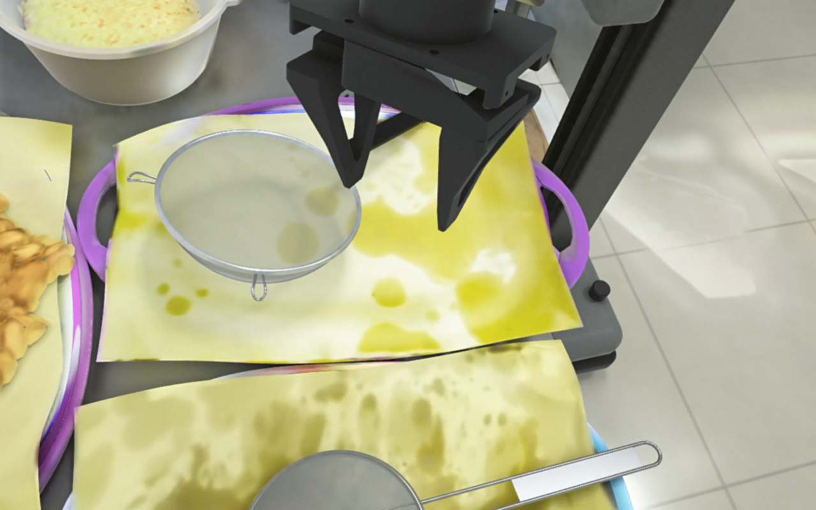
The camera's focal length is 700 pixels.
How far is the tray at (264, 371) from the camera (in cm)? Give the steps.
Actual size ≈ 16.3 cm
Edge pixels: (230, 374), (402, 362)
Size in the image = √((402 - 230)² + (374 - 362)²) = 172 px
Depth = focal length · actual size / size in the image = 700 · 16.3 / 172 = 66.3 cm
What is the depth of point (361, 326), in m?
0.689
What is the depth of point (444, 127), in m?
0.284
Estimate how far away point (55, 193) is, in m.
0.727
